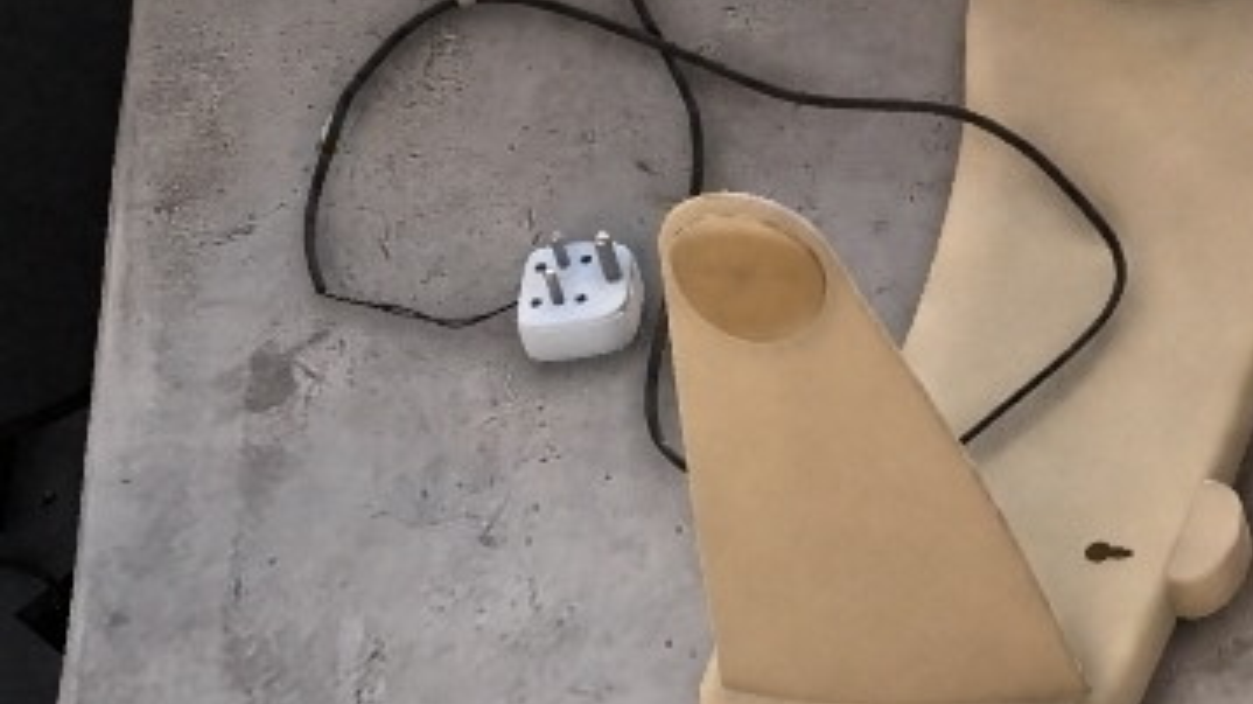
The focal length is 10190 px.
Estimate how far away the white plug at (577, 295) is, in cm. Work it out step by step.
Physical span: about 4.6 cm
Edge pixels: (522, 295), (643, 295)
Span in pixels = 643 - 522 = 121 px
Depth = focal length * physical span / span in pixels = 10190 * 4.6 / 121 = 387.4 cm
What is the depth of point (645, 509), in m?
3.862
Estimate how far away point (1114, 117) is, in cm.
394.0
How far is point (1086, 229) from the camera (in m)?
3.900
